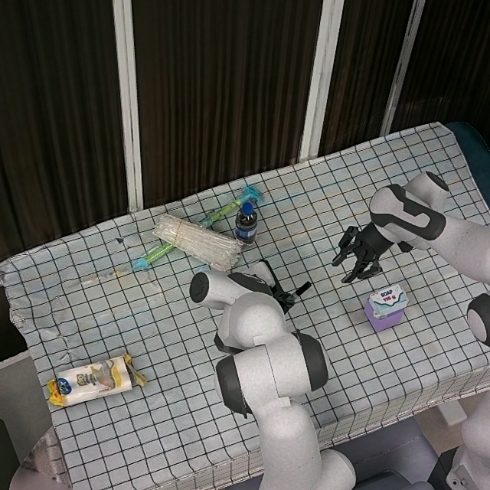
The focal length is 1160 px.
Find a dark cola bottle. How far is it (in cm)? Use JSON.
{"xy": [243, 233], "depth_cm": 298.4}
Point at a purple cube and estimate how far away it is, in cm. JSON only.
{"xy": [393, 319], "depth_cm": 291.1}
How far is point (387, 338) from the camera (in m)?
2.93
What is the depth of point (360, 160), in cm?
320.6
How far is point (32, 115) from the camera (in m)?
2.62
